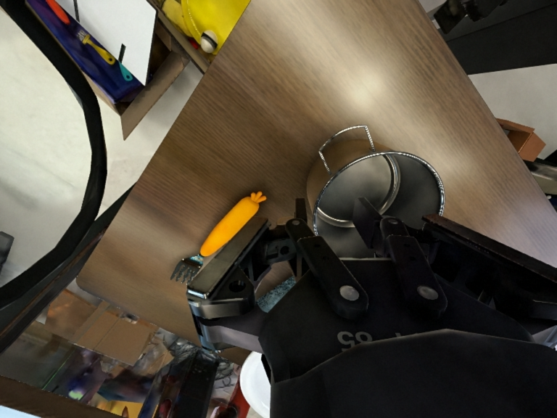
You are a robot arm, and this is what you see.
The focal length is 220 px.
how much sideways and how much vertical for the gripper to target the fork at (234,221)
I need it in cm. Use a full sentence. Aligning the claw with the fork in the end effector's frame takes 8.3 centimetres to the left and 3.4 centimetres down.
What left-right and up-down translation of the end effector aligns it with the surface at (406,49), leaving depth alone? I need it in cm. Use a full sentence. To center the surface at (406,49) on the tool axis, the gripper moves 5.9 centimetres to the right and 11.0 centimetres up.
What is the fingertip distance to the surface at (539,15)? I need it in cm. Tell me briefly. Distance from the fingertips to the surface at (539,15): 35.8 centimetres.
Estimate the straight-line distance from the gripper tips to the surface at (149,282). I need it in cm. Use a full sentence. Measured at the fingertips, my distance to the surface at (149,282) is 24.7 centimetres.
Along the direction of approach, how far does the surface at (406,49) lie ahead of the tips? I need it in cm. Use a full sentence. Projected onto the approach axis, the distance from the fingertips to the surface at (406,49) comes to 5.6 centimetres.
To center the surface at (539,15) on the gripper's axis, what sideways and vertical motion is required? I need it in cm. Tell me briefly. You'd move 25.9 centimetres to the right and 16.4 centimetres up.
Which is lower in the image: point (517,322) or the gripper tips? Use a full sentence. Point (517,322) is lower in the image.
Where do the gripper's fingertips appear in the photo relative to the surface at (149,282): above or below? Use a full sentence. The gripper's fingertips appear above the surface at (149,282) in the photo.
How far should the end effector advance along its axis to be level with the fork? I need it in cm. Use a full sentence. Along the tool axis, the fork sits beyond the tool tip by 3.7 centimetres.
